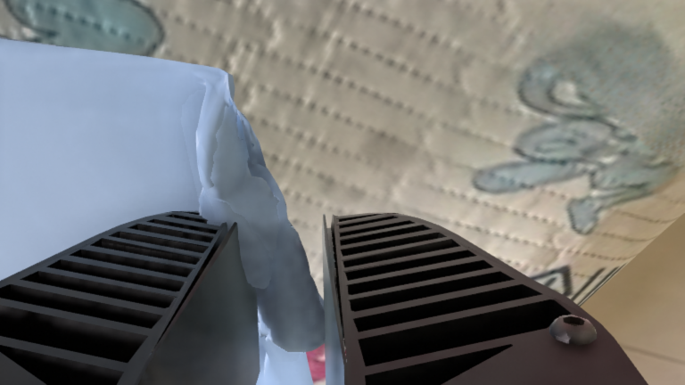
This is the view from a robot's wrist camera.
How much distance lies between the spot at pixel (449, 319) and the spot at pixel (2, 361), point to point (millimetres)? Number only. -> 37
Say the depth of the spot at pixel (39, 247). Give it in millimetres. Number only. -> 122
how far apart the spot at pixel (359, 312) and the spot at pixel (39, 70)
Give it in millimetres. Number only. -> 55
depth from camera for the spot at pixel (39, 70)
Give it in millimetres. Number only. -> 96
The spot at pixel (2, 361) — depth (millimetres)? Number only. -> 60
Camera-to-spot at pixel (28, 306) range (millimetres)? Number only. -> 70
